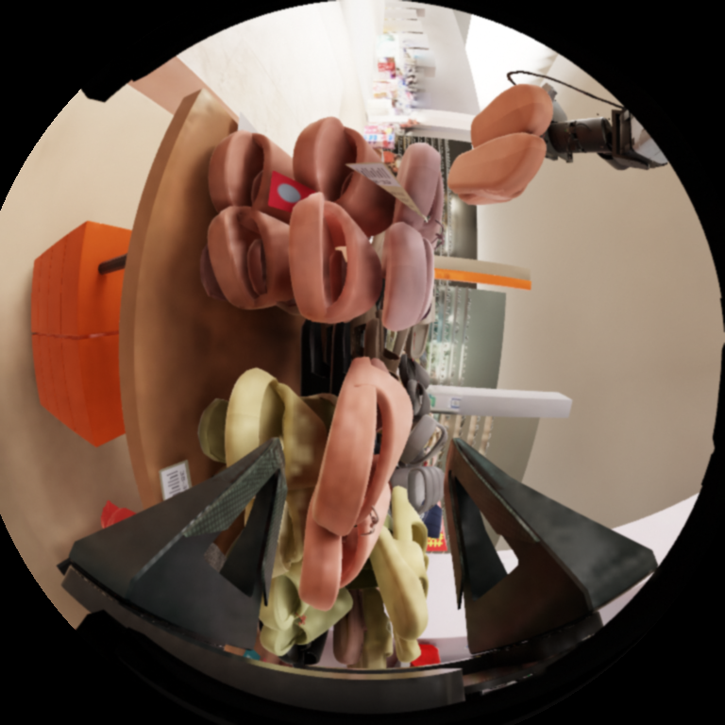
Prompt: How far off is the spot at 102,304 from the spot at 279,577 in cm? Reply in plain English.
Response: They're about 50.5 centimetres apart.

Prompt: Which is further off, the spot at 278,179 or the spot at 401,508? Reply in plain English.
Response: The spot at 401,508 is further away.

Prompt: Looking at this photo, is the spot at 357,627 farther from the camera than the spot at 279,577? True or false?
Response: True

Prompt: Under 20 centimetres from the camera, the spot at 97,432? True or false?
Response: False

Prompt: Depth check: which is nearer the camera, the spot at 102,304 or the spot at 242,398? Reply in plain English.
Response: It's the spot at 242,398.

